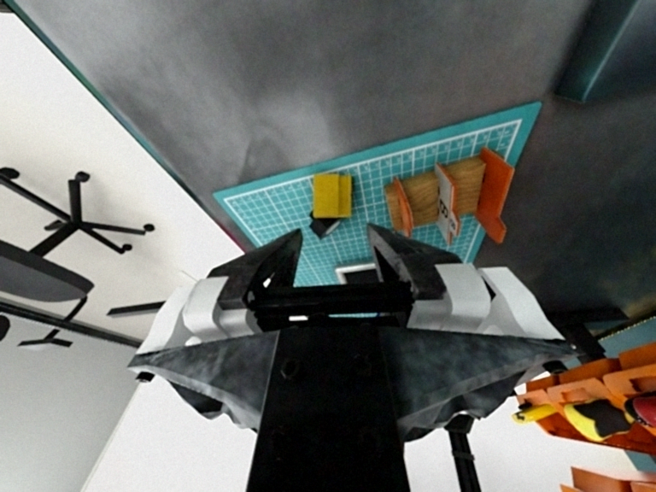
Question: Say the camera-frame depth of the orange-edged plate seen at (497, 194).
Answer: 0.156m

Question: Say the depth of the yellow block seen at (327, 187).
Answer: 0.182m

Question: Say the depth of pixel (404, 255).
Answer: 0.085m

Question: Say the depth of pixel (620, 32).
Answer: 0.102m

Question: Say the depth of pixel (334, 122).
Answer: 0.158m

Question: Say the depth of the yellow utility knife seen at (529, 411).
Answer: 0.298m

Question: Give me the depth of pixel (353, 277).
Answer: 0.309m

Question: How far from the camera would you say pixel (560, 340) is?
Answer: 0.061m

